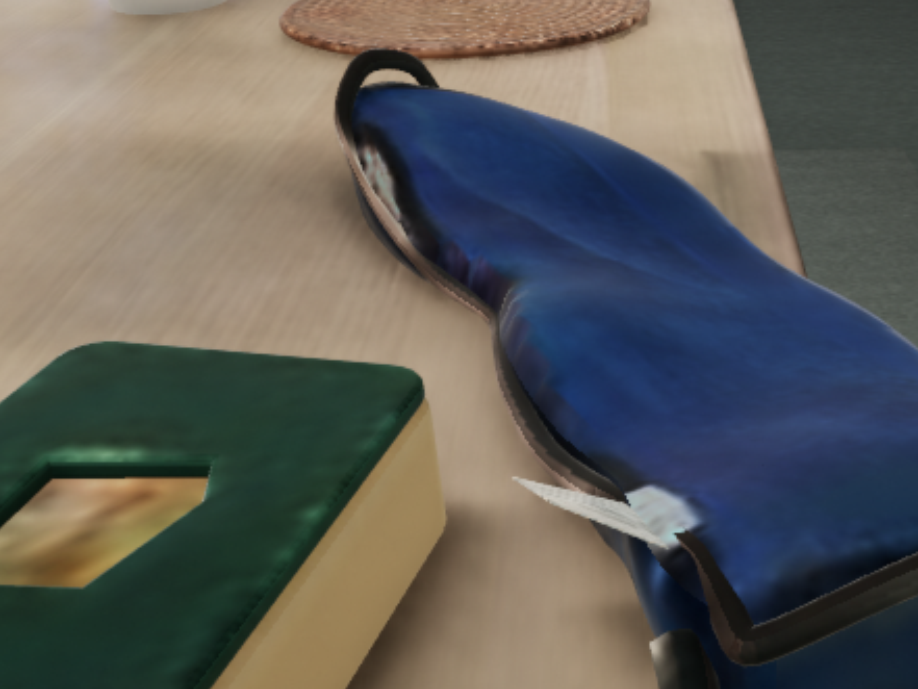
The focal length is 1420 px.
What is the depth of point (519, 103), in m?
0.494
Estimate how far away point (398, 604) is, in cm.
23.7
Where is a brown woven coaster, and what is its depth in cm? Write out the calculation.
Position in the image: (538, 11)
Endpoints: (279, 20), (651, 4)
Size in pixels = sqrt((651 - 279)^2 + (20 - 4)^2) = 372 px
Real size: about 15.5 cm
Depth = focal length * real size / size in pixels = 1420 * 15.5 / 372 = 59.2 cm
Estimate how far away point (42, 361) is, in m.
0.322
